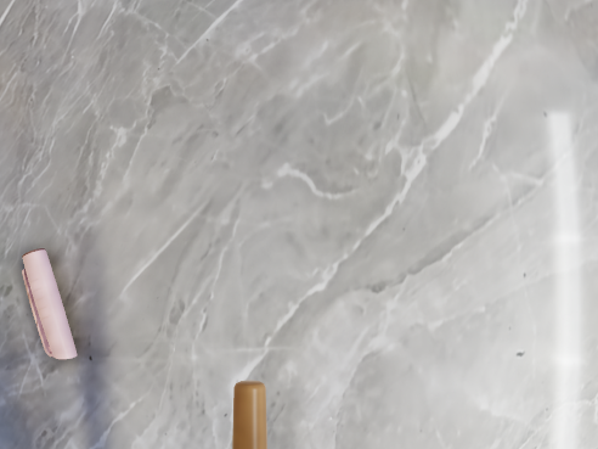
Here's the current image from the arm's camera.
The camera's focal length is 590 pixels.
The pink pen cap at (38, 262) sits 28.4 cm from the camera.
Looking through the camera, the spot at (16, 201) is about 29.9 cm away.
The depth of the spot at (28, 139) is 30.2 cm.
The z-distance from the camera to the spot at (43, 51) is 30.5 cm.
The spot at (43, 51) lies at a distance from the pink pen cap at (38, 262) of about 12.1 cm.
